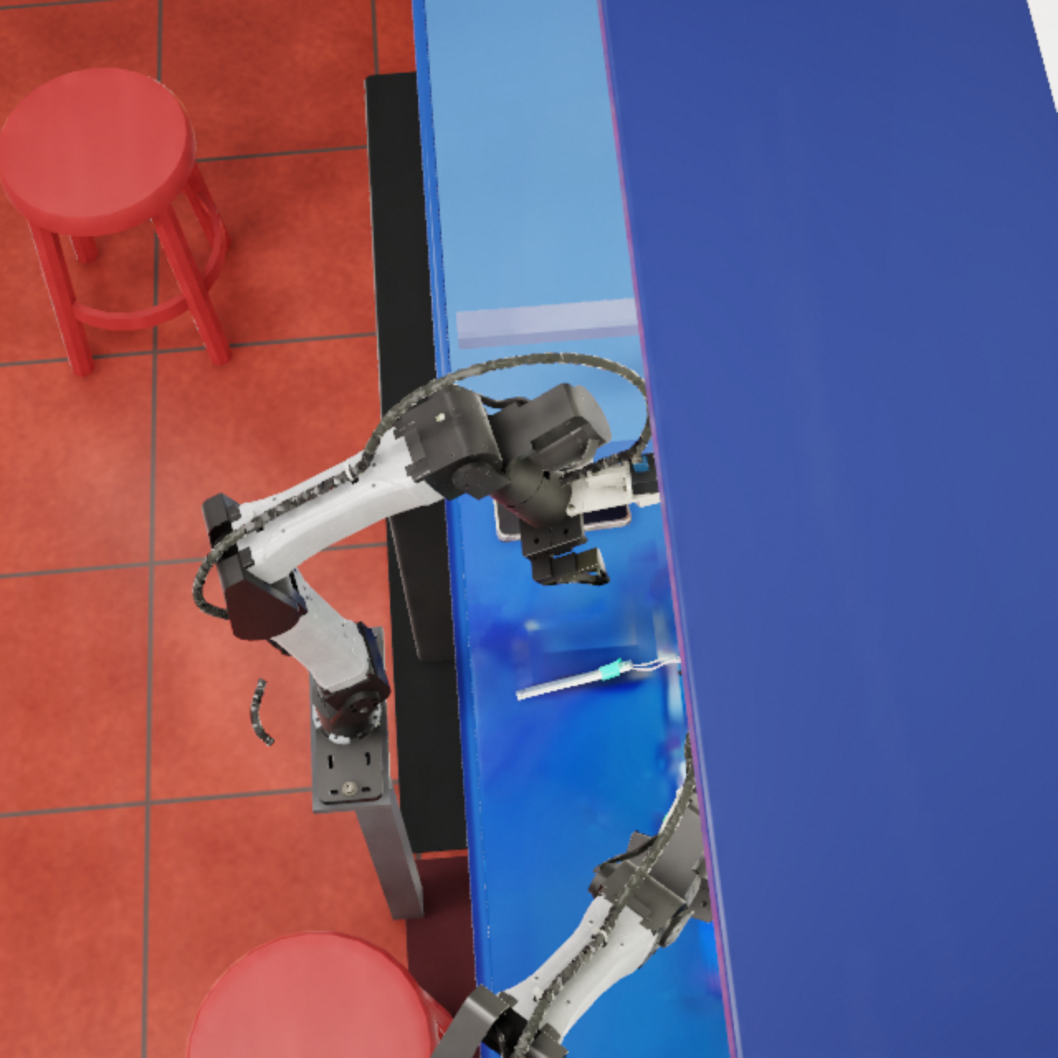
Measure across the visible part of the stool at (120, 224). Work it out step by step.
Physical size ≈ 40.7 cm
Endpoints: (69, 72), (154, 325)
Size in the image = √((154 − 69)² + (325 − 72)²) = 267 px
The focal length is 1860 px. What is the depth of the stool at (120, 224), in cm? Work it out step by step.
Depth = focal length × physical size ÷ size in the image = 1860 × 40.7 ÷ 267 = 283.5 cm
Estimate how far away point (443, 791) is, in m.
2.77
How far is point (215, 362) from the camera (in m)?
3.12
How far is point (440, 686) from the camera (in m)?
2.85
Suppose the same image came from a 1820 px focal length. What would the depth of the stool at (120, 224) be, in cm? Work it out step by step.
Depth = focal length × physical size ÷ size in the image = 1820 × 40.7 ÷ 267 = 277.4 cm
